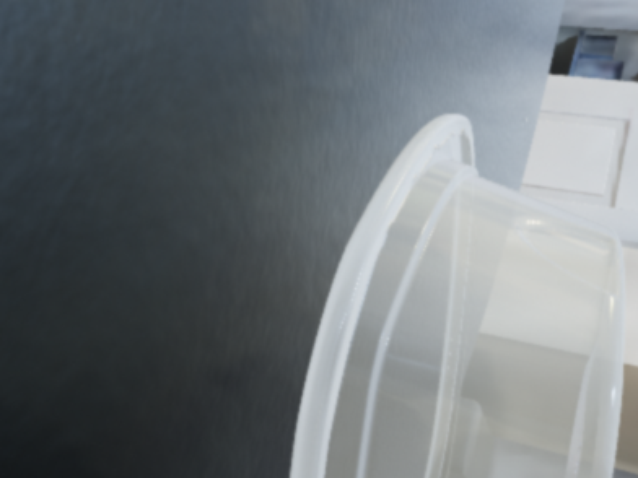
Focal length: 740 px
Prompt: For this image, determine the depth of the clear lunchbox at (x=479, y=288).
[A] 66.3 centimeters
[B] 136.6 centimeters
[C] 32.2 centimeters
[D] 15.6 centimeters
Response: [D] 15.6 centimeters

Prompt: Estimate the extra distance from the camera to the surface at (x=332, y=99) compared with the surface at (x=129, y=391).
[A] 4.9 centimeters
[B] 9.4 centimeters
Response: [A] 4.9 centimeters

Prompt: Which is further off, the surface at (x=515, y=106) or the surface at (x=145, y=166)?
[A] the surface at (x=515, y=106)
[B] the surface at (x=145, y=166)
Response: [A] the surface at (x=515, y=106)

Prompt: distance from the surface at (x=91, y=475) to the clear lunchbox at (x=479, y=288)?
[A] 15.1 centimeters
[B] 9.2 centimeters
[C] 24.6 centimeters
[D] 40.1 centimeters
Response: [B] 9.2 centimeters

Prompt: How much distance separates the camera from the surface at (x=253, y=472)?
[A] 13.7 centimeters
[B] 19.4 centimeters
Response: [A] 13.7 centimeters

